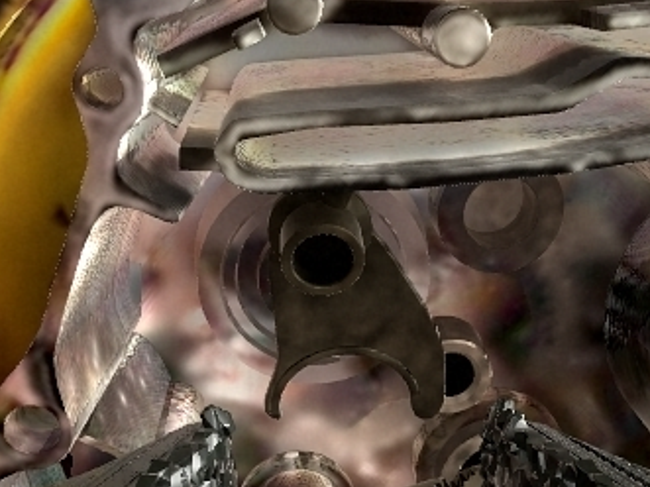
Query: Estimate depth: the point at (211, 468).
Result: around 0.090 m
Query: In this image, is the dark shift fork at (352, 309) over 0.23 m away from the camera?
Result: no
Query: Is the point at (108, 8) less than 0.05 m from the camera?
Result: no
